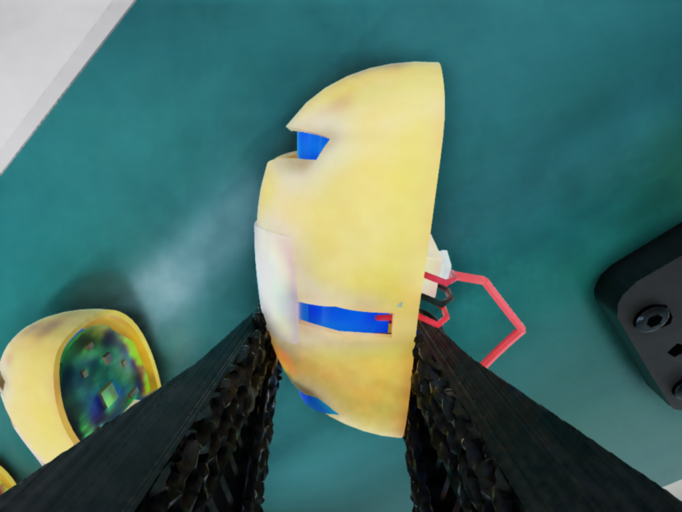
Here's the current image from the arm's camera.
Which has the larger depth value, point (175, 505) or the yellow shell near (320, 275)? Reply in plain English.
It's the yellow shell near (320, 275).
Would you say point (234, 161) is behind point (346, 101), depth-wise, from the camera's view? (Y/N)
Y
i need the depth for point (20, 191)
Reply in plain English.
The camera is 0.089 metres from point (20, 191).
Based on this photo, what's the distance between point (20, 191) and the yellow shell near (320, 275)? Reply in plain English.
Approximately 0.083 metres.
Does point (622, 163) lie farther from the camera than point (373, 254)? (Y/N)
Y
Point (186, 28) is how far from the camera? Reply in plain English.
Maybe 0.075 metres.
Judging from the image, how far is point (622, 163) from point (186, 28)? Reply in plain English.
I'd say 0.113 metres.
